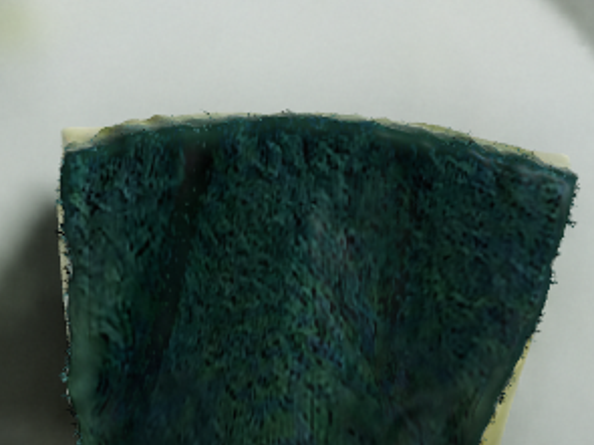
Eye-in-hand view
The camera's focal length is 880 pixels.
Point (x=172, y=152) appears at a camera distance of 7 cm.
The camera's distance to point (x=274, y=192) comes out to 7 cm.
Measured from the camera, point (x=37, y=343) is 11 cm away.
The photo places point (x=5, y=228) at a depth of 11 cm.
